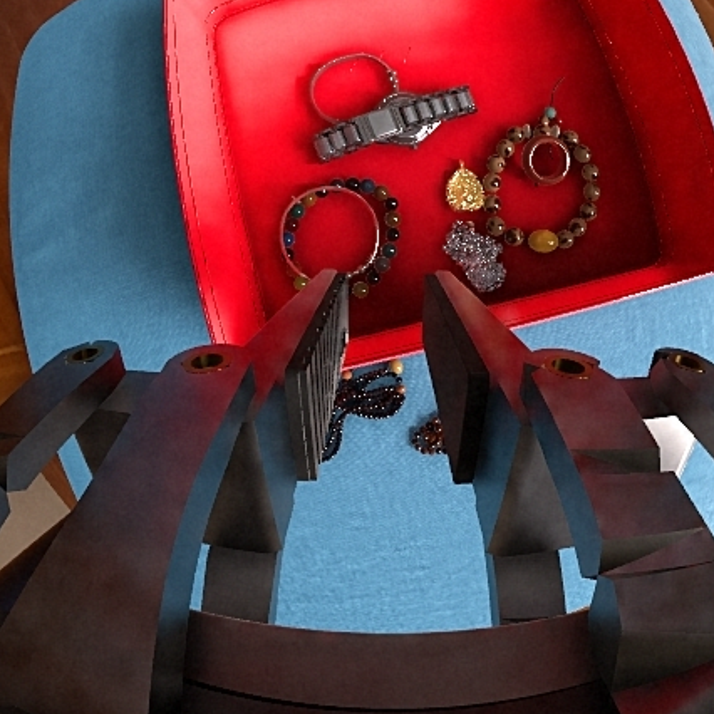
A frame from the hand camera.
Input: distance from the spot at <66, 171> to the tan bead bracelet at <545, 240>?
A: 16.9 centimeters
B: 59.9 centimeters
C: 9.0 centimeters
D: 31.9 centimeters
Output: D
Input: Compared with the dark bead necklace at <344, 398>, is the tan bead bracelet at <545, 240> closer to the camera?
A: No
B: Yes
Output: B
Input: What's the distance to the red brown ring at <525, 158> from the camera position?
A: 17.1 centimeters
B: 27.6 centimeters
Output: A
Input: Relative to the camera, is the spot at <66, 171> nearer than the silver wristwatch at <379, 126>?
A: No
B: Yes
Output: A
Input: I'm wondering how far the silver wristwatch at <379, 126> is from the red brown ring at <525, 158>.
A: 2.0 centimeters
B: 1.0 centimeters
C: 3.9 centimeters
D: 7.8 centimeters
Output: D
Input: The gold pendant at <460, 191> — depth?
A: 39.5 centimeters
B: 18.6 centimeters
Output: B
